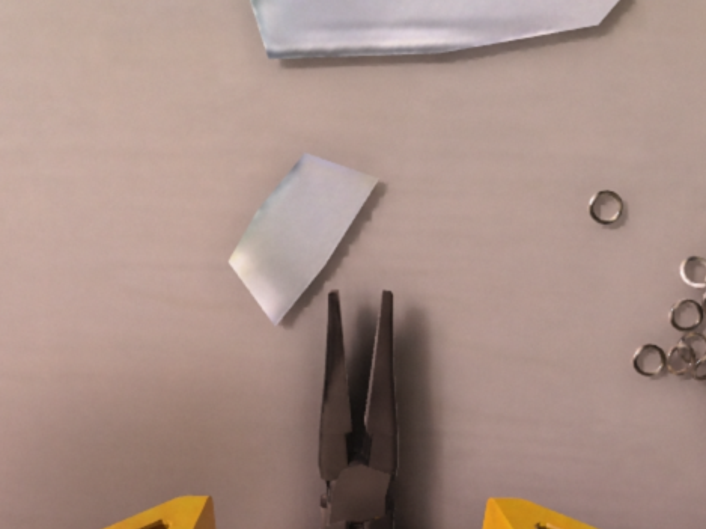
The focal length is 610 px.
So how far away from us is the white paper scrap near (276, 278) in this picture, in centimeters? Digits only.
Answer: 13.8
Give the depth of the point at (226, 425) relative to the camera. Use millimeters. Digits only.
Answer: 144
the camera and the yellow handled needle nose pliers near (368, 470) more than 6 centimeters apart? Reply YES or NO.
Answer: YES
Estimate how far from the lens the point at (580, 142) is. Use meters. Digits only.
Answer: 0.138
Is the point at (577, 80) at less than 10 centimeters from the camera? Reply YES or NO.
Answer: NO
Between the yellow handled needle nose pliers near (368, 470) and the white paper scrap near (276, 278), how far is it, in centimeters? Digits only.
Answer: 4.7
